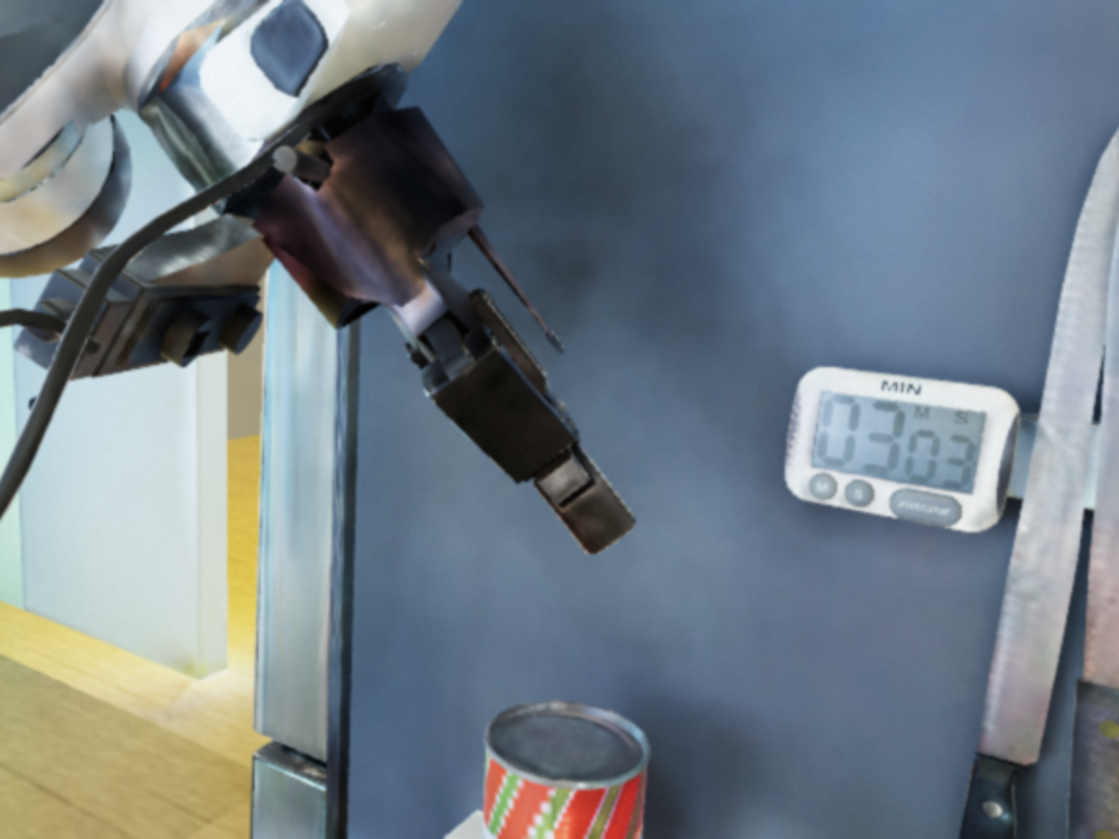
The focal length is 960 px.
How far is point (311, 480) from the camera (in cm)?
65.5
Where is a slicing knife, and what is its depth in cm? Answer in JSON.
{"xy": [1020, 715], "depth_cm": 40.0}
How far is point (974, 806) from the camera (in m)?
0.409
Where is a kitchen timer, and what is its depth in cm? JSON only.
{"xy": [908, 463], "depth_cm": 39.6}
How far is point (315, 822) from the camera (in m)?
0.694
